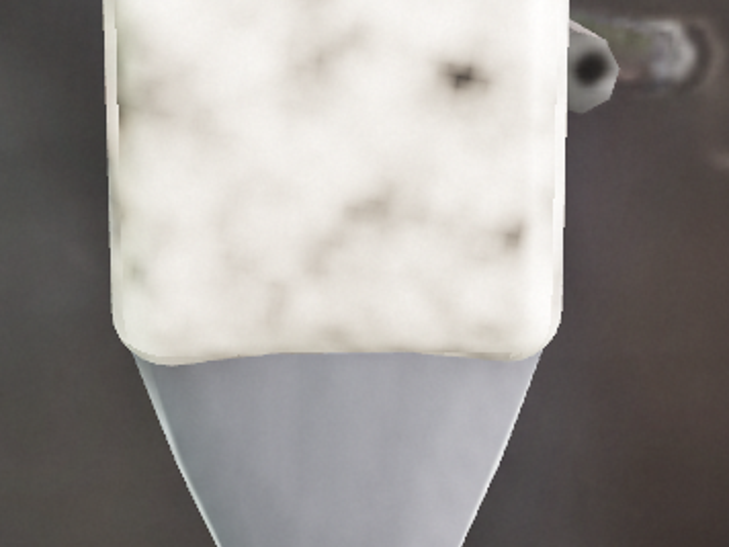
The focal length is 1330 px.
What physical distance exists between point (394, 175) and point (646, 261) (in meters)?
0.06

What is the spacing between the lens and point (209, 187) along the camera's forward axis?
69mm

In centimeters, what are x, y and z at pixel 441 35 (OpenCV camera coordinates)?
(0.4, -1.2, 6.8)

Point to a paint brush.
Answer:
(252, 132)

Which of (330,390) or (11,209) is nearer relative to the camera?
(330,390)

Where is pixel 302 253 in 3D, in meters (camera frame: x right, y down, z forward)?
(-0.003, -0.001, 0.069)

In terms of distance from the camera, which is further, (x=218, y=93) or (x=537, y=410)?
(x=537, y=410)

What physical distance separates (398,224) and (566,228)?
5.7 cm

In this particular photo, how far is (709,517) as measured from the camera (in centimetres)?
13.3

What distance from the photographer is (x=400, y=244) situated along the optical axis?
0.07 m

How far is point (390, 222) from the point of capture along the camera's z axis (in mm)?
69

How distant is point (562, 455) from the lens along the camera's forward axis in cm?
13.0

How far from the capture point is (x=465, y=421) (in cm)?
7.2

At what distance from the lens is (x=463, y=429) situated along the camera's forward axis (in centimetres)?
7.2

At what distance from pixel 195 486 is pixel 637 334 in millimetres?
64

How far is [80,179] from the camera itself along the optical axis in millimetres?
122
